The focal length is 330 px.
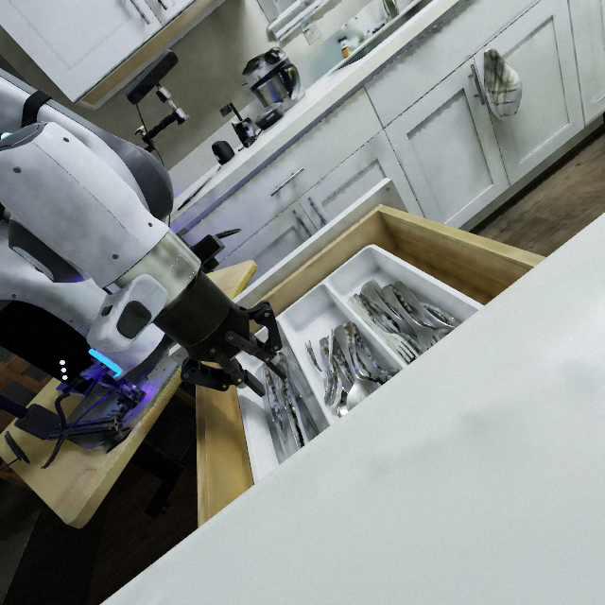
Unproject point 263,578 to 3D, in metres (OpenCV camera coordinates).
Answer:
(-0.017, 0.119, 0.145)

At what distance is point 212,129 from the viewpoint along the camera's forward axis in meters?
1.640

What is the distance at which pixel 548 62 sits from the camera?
4.377 feet

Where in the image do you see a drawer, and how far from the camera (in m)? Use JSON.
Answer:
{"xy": [265, 191], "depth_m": 1.212}

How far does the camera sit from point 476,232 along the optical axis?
5.332 ft

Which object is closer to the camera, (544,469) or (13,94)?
(544,469)

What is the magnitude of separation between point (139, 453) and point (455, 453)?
5.179ft

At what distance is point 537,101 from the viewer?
1390 millimetres

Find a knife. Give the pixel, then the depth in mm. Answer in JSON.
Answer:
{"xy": [288, 404], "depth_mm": 433}

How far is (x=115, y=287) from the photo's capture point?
1.000 feet

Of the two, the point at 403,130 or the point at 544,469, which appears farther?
the point at 403,130

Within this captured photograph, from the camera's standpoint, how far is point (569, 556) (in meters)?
0.098

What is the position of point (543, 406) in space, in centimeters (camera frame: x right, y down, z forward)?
(9.2, 4.0, 12.9)

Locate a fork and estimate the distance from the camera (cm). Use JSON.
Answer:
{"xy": [428, 315], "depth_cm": 39.2}

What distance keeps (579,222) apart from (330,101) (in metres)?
1.077

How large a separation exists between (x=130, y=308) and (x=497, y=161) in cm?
164.2

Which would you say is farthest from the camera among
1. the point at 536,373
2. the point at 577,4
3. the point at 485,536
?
the point at 577,4

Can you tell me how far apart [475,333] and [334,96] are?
1.202 m

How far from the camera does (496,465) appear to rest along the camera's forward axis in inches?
4.88

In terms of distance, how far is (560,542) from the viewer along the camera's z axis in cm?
10.1

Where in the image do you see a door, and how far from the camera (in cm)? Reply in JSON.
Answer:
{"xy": [533, 132], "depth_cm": 144.6}

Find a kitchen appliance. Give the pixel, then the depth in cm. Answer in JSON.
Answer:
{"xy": [269, 69], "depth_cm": 137.9}
